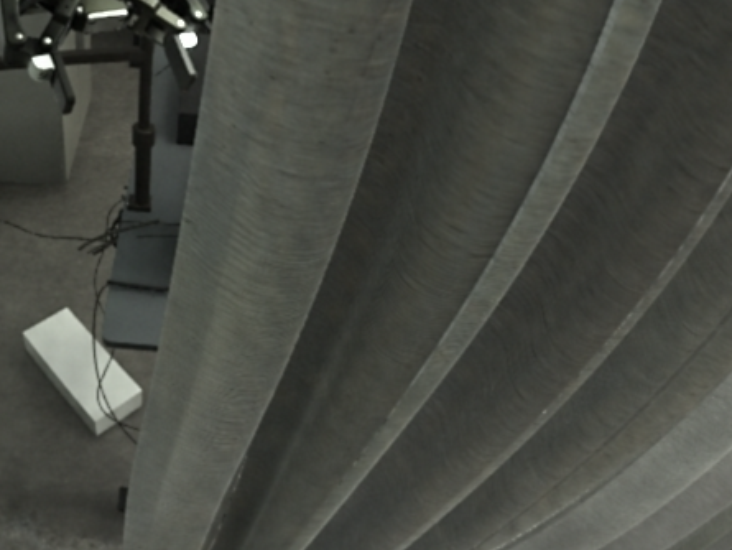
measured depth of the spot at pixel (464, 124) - 0.333 meters.
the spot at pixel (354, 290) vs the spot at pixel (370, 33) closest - The spot at pixel (370, 33).
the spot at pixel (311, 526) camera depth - 0.714 meters.
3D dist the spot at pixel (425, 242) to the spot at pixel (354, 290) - 0.146 meters.
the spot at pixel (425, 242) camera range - 0.385 meters.
